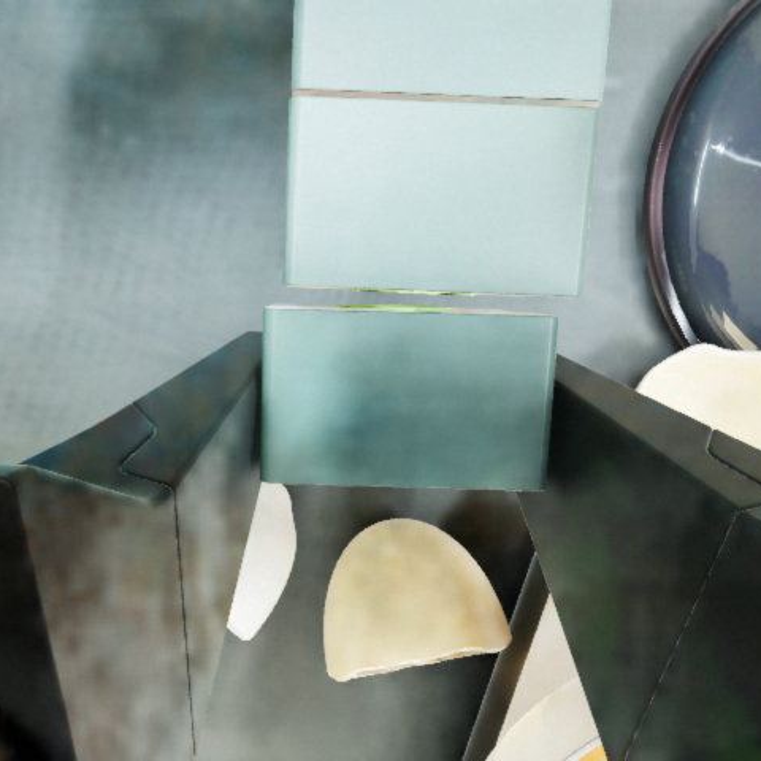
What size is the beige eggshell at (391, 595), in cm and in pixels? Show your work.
Physical size ≈ 3.7 cm
Edge pixels: (325, 608), (486, 577)
Apparent size = √((486 − 325)² + (608 − 577)²) = 164 px
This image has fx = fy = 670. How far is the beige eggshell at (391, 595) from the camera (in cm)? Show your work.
Depth = focal length × physical size / apparent size = 670 × 3.7 / 164 = 15.1 cm
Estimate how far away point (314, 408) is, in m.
0.082
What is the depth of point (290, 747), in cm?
18.5
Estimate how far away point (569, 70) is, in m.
0.076
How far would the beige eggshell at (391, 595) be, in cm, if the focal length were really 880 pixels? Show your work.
Depth = focal length × physical size / apparent size = 880 × 3.7 / 164 = 19.9 cm
